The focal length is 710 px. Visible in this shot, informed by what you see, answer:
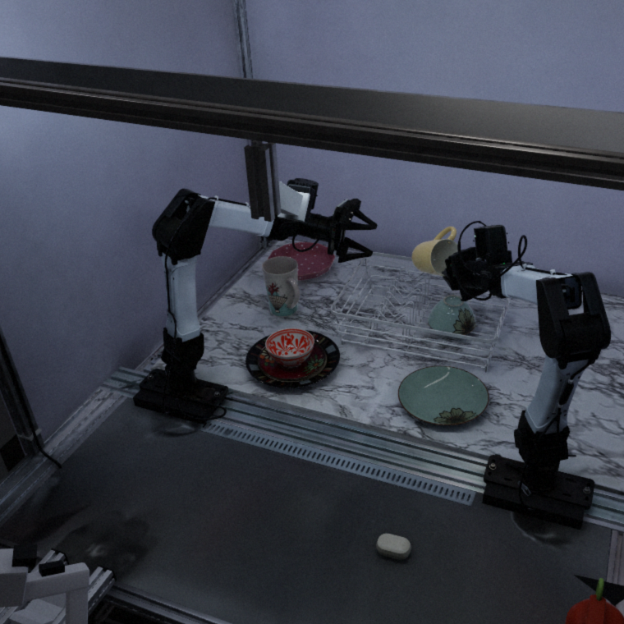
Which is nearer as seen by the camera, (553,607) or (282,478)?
(553,607)

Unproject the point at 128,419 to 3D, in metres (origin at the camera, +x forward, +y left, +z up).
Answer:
(1.607, 0.406, -0.238)

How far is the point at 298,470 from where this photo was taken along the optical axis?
1444mm

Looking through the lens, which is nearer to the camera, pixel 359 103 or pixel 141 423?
pixel 359 103

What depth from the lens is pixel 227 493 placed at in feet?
4.61

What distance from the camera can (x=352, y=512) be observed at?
4.415 ft

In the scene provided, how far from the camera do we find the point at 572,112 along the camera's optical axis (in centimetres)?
79.4

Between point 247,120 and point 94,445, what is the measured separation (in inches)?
36.94

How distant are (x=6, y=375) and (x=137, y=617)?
976 mm

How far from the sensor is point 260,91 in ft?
3.07

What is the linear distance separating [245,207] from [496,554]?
85.5 cm

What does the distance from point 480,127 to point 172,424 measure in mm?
1019

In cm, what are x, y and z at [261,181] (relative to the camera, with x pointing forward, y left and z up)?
(89.7, 6.3, 16.4)

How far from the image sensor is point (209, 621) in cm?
118.0

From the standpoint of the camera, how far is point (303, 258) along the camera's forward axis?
7.036 feet

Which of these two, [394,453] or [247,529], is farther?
[394,453]

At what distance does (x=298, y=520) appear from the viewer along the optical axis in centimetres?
134.0
